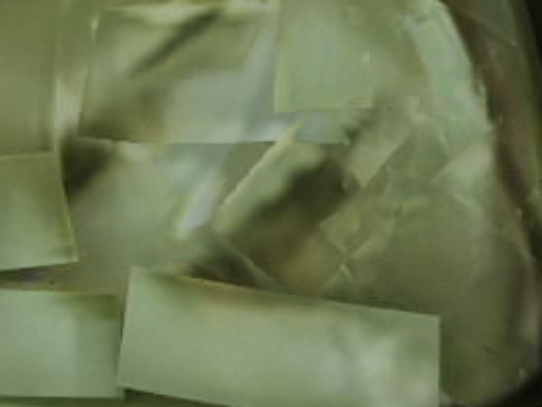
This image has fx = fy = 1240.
The distance between the camera and the spot at (312, 229) comes out to 18.5 cm.
In this image, the depth of the strip seen at (356, 378) is roughly 17.5 cm.
The estimated depth of the spot at (376, 156) from the camera is 18.5 cm.
The actual distance between the spot at (376, 156) and the strip seen at (356, 378) is close to 3.3 cm.
